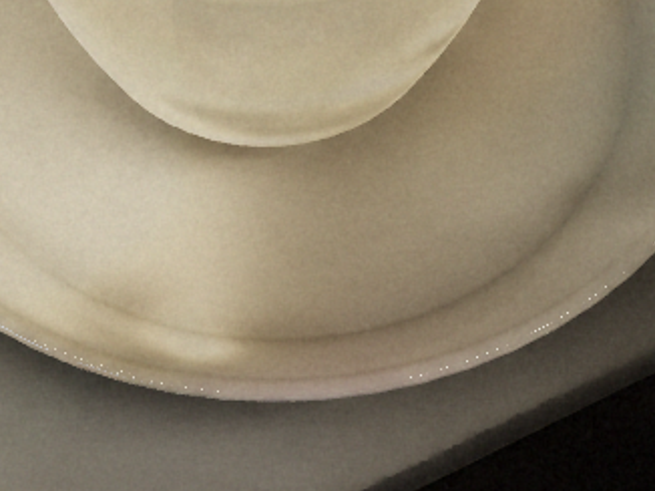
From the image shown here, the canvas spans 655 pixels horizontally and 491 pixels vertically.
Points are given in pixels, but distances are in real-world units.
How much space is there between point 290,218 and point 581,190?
3.6 cm

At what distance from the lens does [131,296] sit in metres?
0.376

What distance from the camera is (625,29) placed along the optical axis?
1.304ft

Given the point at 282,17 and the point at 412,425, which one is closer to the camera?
the point at 282,17

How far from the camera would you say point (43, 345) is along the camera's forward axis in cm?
35.9

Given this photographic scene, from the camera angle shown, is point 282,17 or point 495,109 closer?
point 282,17

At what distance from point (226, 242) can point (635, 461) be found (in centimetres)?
5.8

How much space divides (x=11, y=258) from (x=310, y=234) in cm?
3.6

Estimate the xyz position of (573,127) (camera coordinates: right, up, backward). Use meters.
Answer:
(0.030, 0.015, -0.389)

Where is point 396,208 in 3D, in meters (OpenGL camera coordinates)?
(0.008, 0.005, -0.383)

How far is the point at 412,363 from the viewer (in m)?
0.357

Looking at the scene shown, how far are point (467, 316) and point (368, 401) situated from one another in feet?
0.053

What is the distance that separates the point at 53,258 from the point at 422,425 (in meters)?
0.049

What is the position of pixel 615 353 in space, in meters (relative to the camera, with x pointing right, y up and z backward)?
(0.035, -0.013, -0.378)

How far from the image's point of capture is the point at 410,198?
384mm

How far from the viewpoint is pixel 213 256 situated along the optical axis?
37.9 centimetres

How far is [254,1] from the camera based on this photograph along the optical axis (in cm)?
34.0

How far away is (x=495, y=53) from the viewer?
396 mm

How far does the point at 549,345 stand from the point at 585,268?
15mm

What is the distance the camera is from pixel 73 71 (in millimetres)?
395
